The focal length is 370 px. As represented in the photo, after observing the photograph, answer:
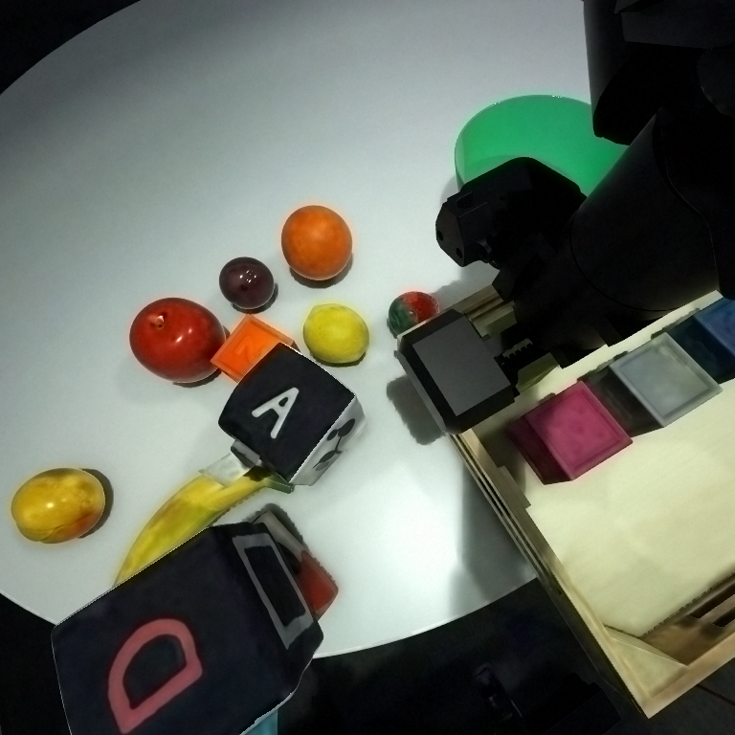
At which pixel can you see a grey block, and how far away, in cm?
(626, 388), 27.4 cm

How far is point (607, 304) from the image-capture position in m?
0.146

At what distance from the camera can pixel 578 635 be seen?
0.852 feet

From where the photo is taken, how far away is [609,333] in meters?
0.155

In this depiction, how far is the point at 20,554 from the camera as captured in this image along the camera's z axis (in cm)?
32.7

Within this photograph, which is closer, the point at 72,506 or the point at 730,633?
the point at 730,633

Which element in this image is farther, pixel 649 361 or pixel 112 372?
pixel 112 372

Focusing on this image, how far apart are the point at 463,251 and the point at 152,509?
13.16 inches

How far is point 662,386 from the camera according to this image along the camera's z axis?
272mm

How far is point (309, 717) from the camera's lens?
2.834ft

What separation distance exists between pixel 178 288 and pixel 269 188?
165mm

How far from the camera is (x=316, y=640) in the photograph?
198 millimetres

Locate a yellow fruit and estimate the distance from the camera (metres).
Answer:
(59,508), 0.291 metres

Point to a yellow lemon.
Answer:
(343, 333)

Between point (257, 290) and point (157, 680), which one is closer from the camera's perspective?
point (157, 680)

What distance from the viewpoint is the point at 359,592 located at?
0.963ft

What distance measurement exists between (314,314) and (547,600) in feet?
3.186

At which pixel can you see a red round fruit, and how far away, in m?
[188,342], 0.313 m

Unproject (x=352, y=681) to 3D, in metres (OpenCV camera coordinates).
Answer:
(-0.035, 0.743, 0.881)

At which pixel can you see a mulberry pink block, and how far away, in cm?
[553,434], 26.8 cm

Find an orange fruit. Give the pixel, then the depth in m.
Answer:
[317,228], 0.338 m

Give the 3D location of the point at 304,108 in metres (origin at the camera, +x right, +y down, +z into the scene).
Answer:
(-0.084, -0.348, 0.501)

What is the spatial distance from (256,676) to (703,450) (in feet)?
1.172
